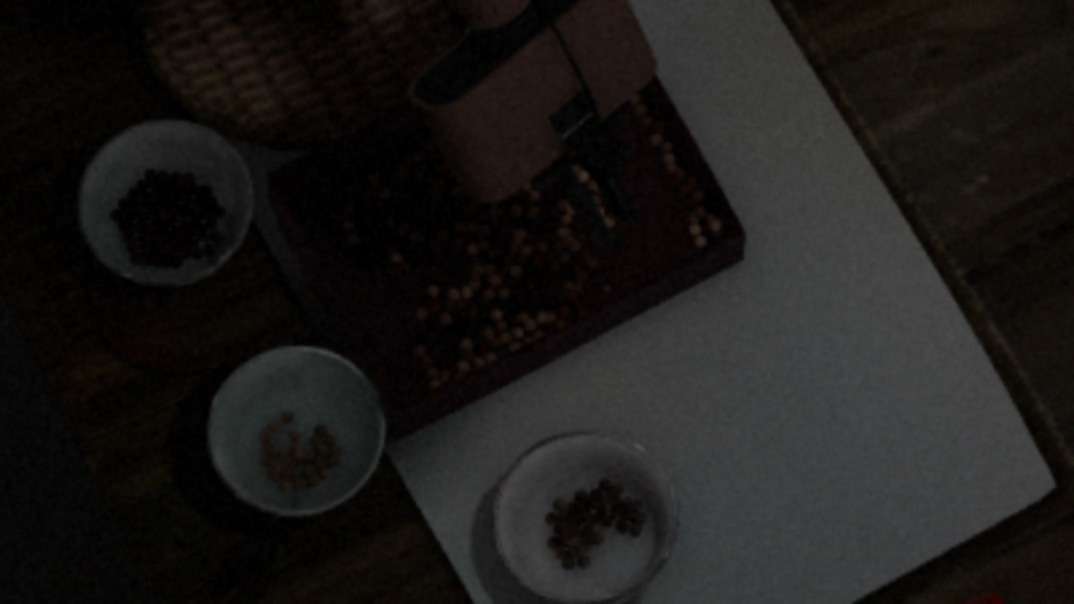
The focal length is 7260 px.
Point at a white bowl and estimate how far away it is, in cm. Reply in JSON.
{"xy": [194, 140], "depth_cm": 463.2}
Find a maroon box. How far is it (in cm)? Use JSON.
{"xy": [318, 216], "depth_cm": 463.8}
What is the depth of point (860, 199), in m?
4.66
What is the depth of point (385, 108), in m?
4.66
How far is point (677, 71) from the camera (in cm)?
469.2
